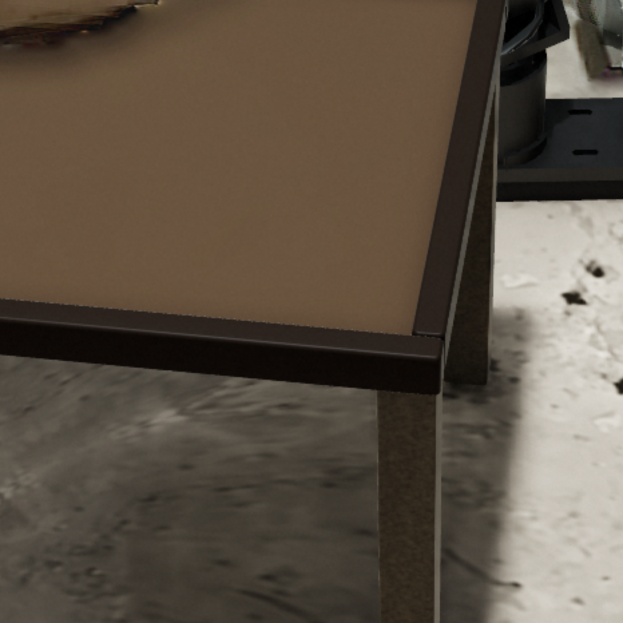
Tell me how far into the scene the low table at (213,110) sits, measured from the camera.
Answer: ~105.6 centimetres
Tell me how far into the scene the point at (199,40) sits, measured from the camera.
Answer: ~109.8 centimetres
Tell me how far into the scene the point at (389,118) sits, measured from the camera.
Answer: ~104.8 centimetres
Tell me how far into the scene the point at (397,320) sits, measured from the camera.
Answer: ~94.5 centimetres
